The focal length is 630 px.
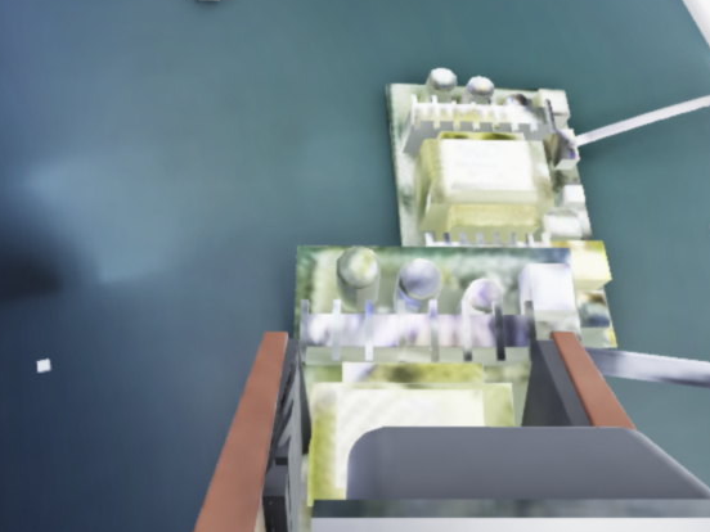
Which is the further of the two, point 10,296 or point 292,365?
point 10,296

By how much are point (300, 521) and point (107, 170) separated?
0.138m

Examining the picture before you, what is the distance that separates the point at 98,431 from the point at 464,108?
15.5cm

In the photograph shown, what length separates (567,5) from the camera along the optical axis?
0.904 feet

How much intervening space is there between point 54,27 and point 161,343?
130 millimetres

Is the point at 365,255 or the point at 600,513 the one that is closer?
the point at 600,513

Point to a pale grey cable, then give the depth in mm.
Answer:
[641, 370], 146 mm

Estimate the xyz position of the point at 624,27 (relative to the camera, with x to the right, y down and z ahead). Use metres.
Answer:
(0.118, -0.104, 0.275)

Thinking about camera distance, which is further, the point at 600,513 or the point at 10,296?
the point at 10,296

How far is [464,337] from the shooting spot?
0.439 feet

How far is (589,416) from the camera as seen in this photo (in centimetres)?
9.8

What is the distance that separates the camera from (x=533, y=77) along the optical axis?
25.8 centimetres

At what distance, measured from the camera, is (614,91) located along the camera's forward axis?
0.261m

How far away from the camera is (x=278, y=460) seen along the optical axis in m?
0.092

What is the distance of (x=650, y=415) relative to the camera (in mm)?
210

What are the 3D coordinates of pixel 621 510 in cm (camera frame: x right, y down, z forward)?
(1.4, 1.3, 3.3)

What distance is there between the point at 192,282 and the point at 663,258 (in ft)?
0.554

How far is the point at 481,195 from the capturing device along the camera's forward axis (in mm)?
202
